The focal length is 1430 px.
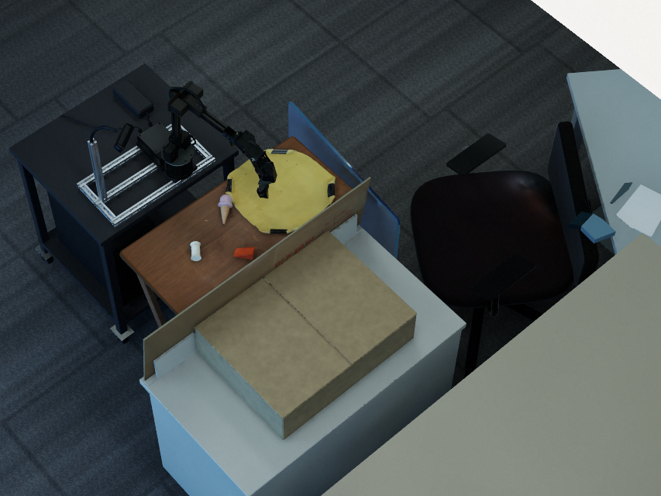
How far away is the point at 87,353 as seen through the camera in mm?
4770

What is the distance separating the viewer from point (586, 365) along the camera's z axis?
154.58 inches

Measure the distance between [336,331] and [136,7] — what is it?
2180 mm

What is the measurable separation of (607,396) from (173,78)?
2321 mm

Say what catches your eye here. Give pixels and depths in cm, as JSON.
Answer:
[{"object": "cardboard sheet", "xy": [356, 205], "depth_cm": 421.6}, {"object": "shipping box", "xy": [351, 322], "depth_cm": 400.8}]

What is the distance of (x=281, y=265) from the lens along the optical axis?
4.111 m

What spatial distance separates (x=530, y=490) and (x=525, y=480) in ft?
0.105

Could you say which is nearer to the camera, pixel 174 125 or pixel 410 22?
pixel 174 125

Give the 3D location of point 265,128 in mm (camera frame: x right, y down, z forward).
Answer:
(-242, -444, 5319)

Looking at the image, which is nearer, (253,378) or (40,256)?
(253,378)

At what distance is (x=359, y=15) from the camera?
18.526ft

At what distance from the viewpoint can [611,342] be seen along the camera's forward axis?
13.022 feet

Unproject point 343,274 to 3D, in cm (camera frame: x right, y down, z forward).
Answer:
(3.8, 7.6, 409.7)

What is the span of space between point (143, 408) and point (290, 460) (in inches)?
35.22

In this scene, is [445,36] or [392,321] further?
[445,36]

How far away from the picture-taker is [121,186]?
4.337 m

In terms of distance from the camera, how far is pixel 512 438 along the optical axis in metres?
3.798

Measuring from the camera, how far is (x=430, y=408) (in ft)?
12.609
